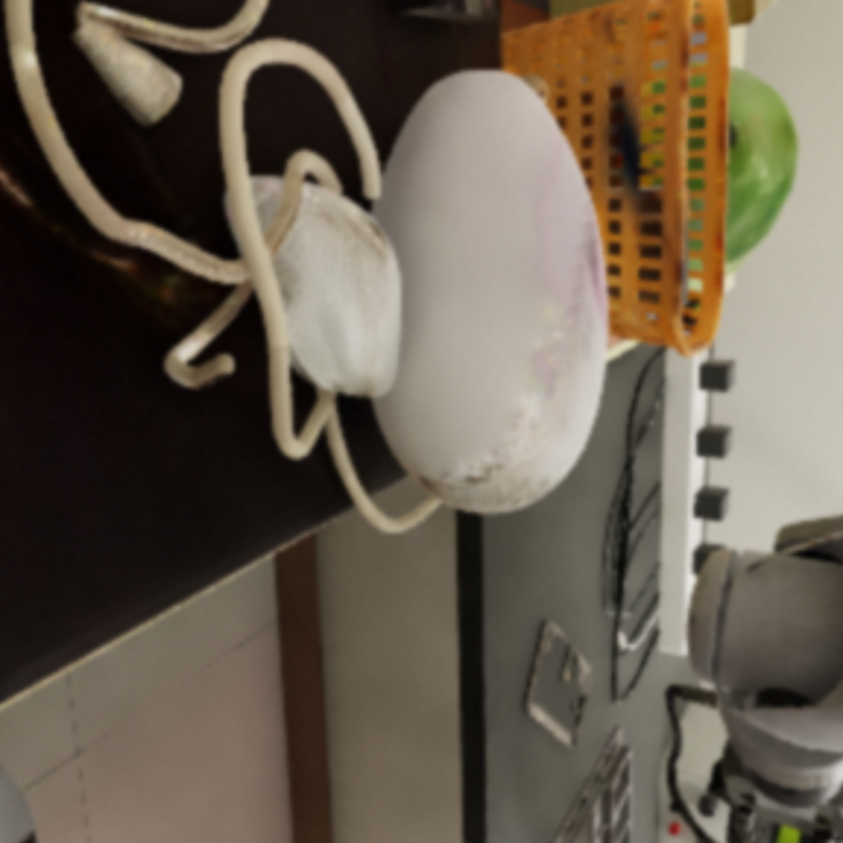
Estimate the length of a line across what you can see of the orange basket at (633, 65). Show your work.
Real span ≈ 16.6 cm
Edges: (605, 6), (714, 341)
Span in pixels = √((714 - 605)² + (341 - 6)²) = 352 px
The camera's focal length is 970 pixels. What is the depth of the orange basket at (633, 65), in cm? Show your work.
Distance from the camera = focal length · real span / span in pixels = 970 · 16.6 / 352 = 45.7 cm
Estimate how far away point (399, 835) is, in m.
1.603
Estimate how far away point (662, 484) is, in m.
0.942
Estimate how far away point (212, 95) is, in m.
0.278
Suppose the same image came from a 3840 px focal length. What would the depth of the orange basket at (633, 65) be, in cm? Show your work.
Distance from the camera = focal length · real span / span in pixels = 3840 · 16.6 / 352 = 181.1 cm
